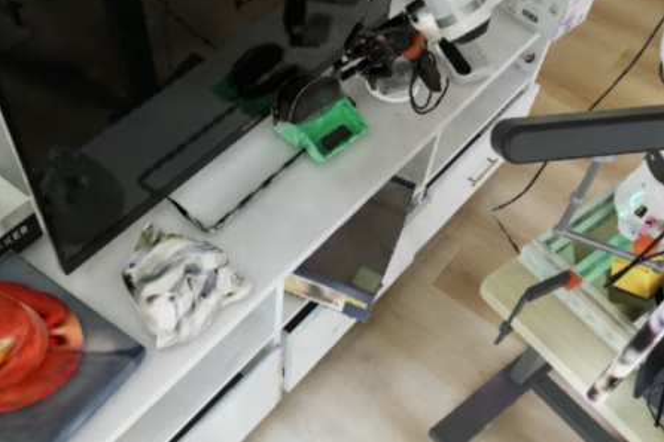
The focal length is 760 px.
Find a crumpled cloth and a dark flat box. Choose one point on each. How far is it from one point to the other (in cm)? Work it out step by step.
Crumpled cloth: at (186, 273), depth ≈ 124.9 cm
Dark flat box: at (63, 415), depth ≈ 116.7 cm
Gap across the image ≈ 28.1 cm
Depth gap = 124.9 − 116.7 = 8.2 cm
Total distance = √(gap across the image² + depth gap²) = √(28.1² + 8.2²) = 29.3 cm
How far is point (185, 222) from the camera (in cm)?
143.0
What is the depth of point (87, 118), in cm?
112.5
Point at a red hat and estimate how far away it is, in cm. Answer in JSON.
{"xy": [20, 365], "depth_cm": 116.1}
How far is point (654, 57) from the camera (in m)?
2.780
